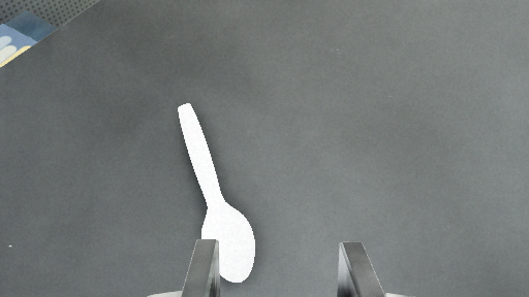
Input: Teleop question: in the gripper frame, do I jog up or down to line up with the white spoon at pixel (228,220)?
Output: Down.
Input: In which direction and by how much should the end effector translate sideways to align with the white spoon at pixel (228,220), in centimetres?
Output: 2.7 centimeters to the left.
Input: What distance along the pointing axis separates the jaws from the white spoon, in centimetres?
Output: About 14.3 centimeters.
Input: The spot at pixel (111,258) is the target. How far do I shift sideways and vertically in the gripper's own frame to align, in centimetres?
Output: 9.6 centimeters to the left, 6.1 centimeters down.
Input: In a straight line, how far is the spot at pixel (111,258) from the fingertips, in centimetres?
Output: About 17.0 centimeters.
